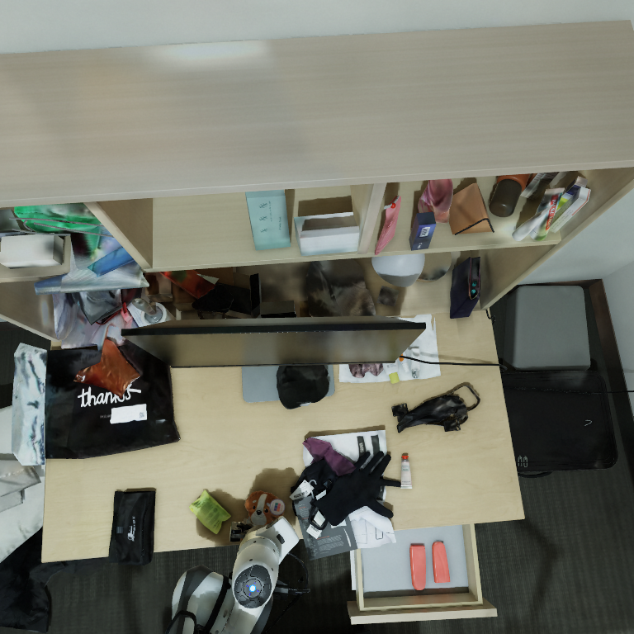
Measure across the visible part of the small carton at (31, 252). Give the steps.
Physical size ≈ 5.9 cm
Endpoints: (30, 234), (32, 267)
Size in the image = √((32 - 30)² + (267 - 234)²) = 33 px
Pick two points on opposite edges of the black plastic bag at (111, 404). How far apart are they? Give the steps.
Physical size ≈ 42.7 cm
Endpoints: (12, 404), (174, 404)
Size in the image = 174 - 12 = 162 px
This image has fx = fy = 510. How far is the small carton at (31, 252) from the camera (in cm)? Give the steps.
Depth = focal length · physical size / size in the image = 510 · 5.9 / 33 = 91.2 cm
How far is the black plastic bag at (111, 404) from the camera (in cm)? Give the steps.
Depth = focal length · physical size / size in the image = 510 · 42.7 / 162 = 134.4 cm
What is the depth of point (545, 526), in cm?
201.5
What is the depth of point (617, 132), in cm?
70.8
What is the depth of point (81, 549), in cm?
127.4
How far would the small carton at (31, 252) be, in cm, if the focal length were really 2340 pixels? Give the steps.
Depth = focal length · physical size / size in the image = 2340 · 5.9 / 33 = 418.4 cm
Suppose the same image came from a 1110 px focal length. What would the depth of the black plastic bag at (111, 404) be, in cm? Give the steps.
Depth = focal length · physical size / size in the image = 1110 · 42.7 / 162 = 292.6 cm
